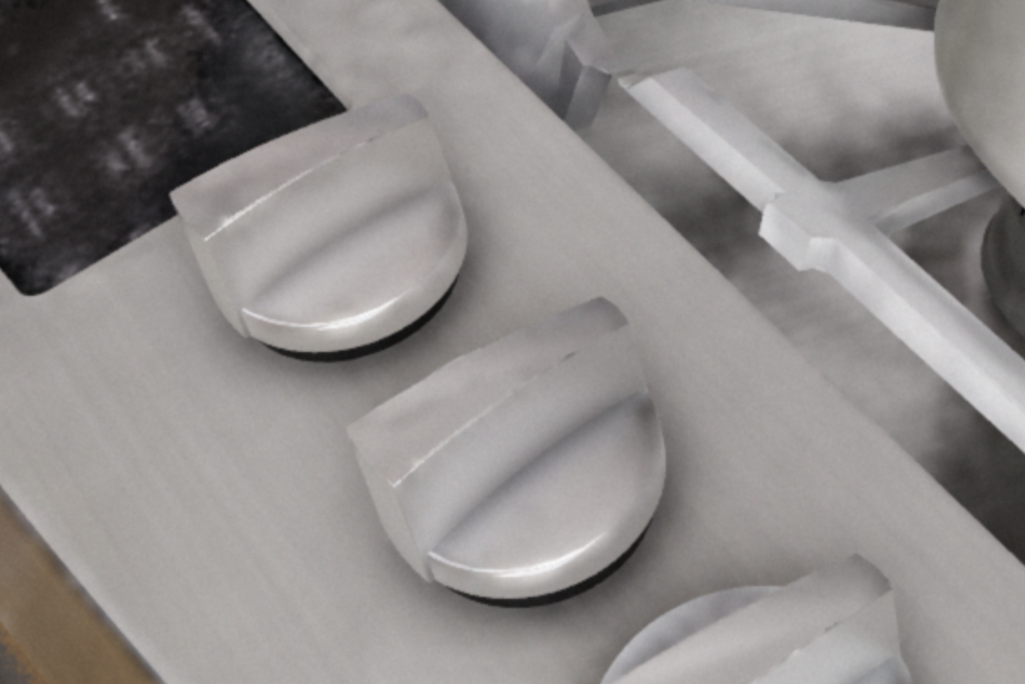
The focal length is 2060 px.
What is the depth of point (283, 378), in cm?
40.7
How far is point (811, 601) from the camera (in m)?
0.310
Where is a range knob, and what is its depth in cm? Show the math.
Position in the image: (530, 514)
Edges: (386, 531), (658, 415)
Size in pixels = √((658 - 386)² + (531 - 415)²) = 296 px
Real size ≈ 5.2 cm
Distance = focal length × real size / size in pixels = 2060 × 5.2 / 296 = 36.2 cm
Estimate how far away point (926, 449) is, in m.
0.465
